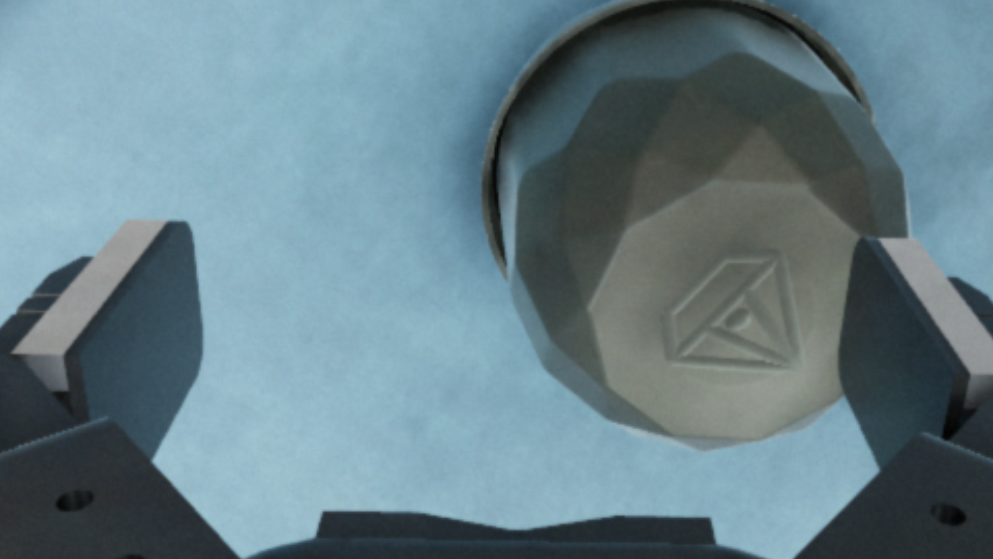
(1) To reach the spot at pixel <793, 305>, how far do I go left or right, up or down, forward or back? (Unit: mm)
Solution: right 42 mm, down 15 mm, forward 20 mm
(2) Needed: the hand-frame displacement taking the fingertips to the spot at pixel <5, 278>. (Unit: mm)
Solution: left 116 mm, down 41 mm, forward 87 mm
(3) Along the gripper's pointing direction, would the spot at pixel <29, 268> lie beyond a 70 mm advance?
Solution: yes
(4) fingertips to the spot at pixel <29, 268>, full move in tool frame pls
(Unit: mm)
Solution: left 110 mm, down 39 mm, forward 87 mm
